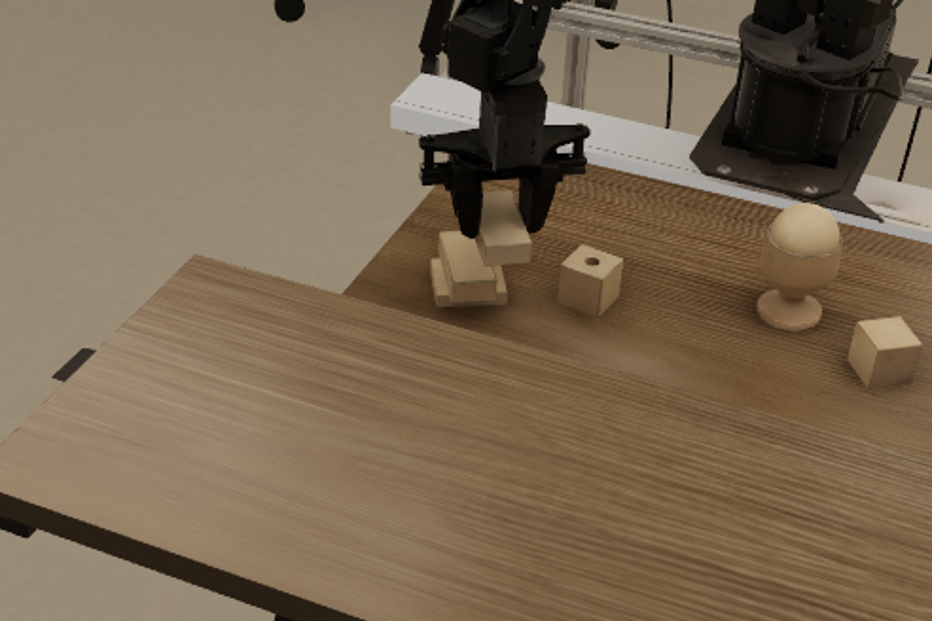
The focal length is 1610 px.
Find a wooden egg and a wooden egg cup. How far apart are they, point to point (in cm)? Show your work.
Wooden egg: pixel (815, 237), depth ~ 97.5 cm
Wooden egg cup: pixel (798, 307), depth ~ 101.8 cm
Offset in the image plane ~ 3.9 cm
Depth offset = 101.8 - 97.5 = 4.3 cm
Straight-line distance = sqrt(offset in the image plane**2 + depth offset**2) = sqrt(3.9**2 + 4.3**2) = 5.8 cm
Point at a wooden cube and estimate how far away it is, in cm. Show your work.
Location: (898, 353)
Opposite edges: (848, 357), (922, 348)
Size in the image = sqrt((922 - 848)**2 + (357 - 348)**2) = 75 px
True size ~ 4.5 cm
Depth = focal length * true size / size in the image = 1610 * 4.5 / 75 = 96.6 cm
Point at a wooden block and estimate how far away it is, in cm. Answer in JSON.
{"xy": [499, 245], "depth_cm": 96.8}
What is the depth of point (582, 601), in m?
0.651
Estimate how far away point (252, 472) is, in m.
0.711
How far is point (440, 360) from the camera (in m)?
0.773
